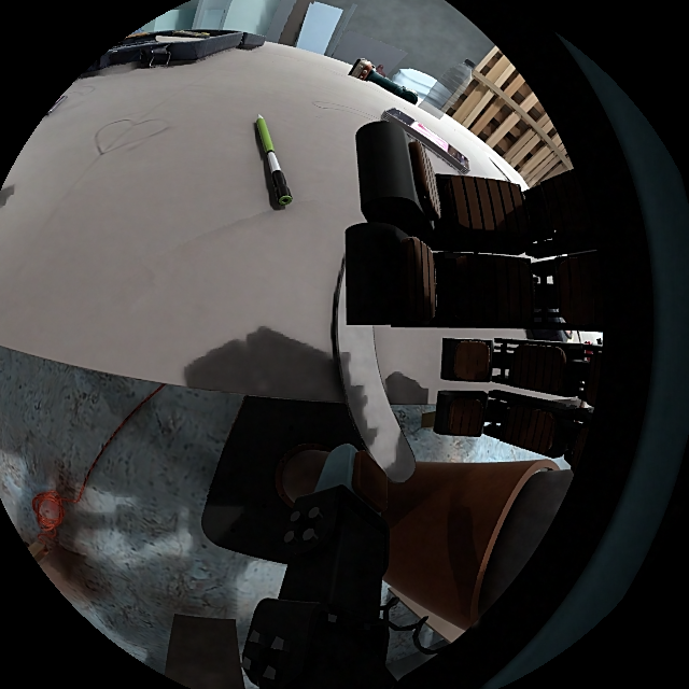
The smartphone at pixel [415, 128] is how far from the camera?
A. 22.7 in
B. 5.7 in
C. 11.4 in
C. 11.4 in
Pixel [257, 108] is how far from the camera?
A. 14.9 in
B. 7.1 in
B. 7.1 in
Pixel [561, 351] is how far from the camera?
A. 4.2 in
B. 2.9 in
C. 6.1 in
B. 2.9 in
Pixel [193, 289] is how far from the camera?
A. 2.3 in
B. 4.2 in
B. 4.2 in
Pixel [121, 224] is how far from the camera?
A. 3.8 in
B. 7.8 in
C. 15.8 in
A. 3.8 in
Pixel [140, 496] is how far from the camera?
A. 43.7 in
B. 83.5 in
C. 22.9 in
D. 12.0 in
C. 22.9 in
